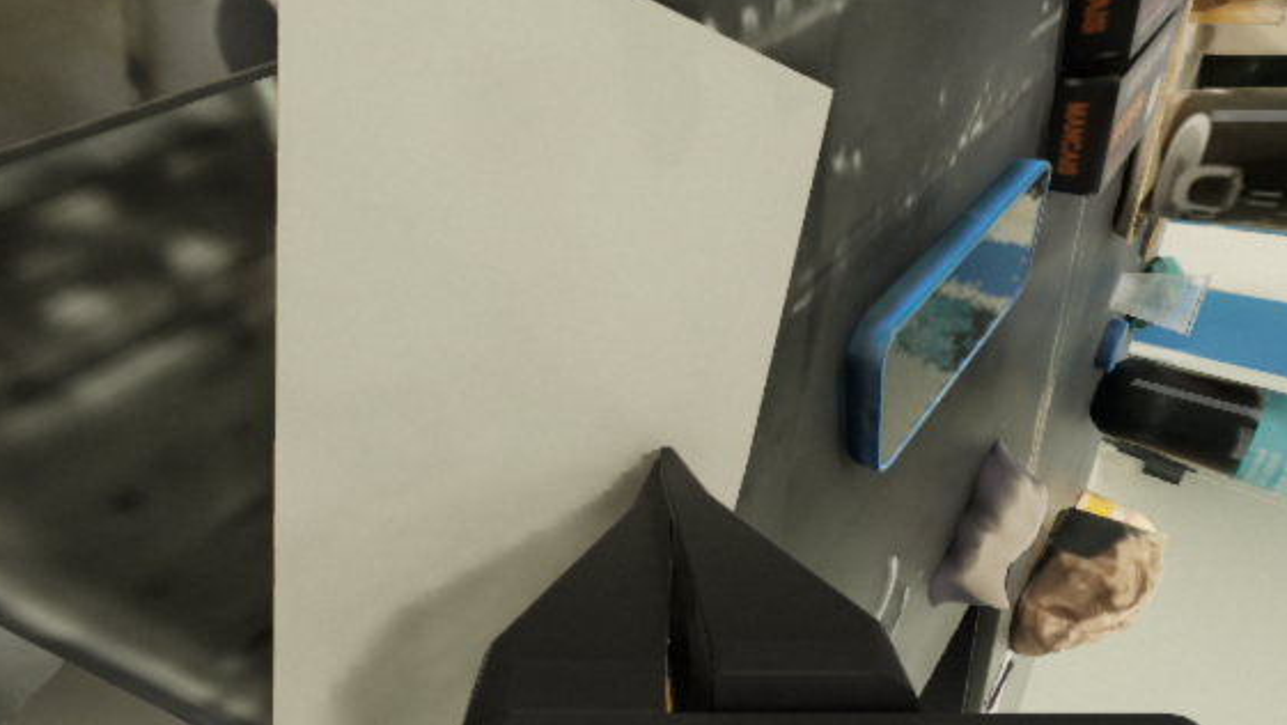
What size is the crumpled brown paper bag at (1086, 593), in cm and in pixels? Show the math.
Real size: about 19.9 cm
Edges: (1061, 649), (1121, 520)
Size in the image = sqrt((1121 - 1061)^2 + (649 - 520)^2) = 142 px
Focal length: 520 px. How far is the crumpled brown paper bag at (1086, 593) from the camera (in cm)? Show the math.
Distance from the camera = focal length * real size / size in the image = 520 * 19.9 / 142 = 72.9 cm
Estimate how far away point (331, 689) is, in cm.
8.7
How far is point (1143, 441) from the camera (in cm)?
66.8
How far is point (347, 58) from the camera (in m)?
0.07
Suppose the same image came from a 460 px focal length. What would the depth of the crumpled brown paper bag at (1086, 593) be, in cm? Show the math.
Distance from the camera = focal length * real size / size in the image = 460 * 19.9 / 142 = 64.5 cm
